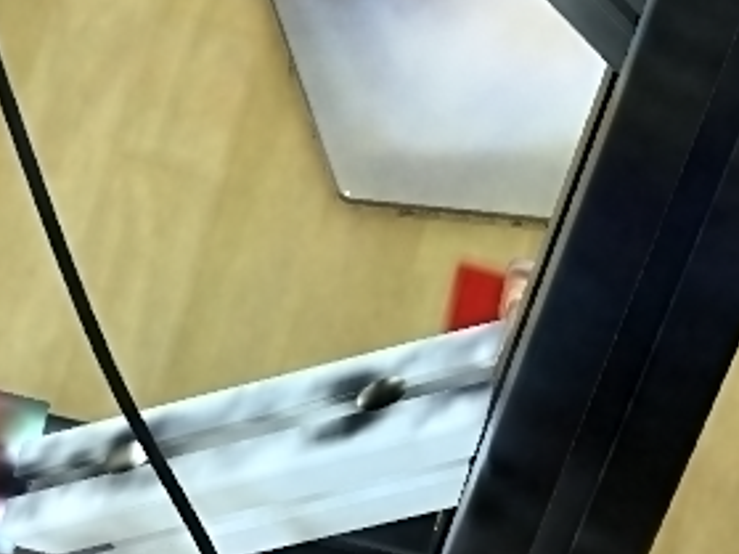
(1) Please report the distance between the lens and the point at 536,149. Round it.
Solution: 1.7 m
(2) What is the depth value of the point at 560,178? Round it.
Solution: 1.7 m
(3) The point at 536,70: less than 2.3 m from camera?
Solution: Yes
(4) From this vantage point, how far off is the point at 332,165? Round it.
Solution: 1.7 m
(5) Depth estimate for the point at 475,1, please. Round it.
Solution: 1.8 m
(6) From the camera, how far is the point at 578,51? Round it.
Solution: 1.8 m
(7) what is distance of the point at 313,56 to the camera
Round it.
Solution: 1.8 m
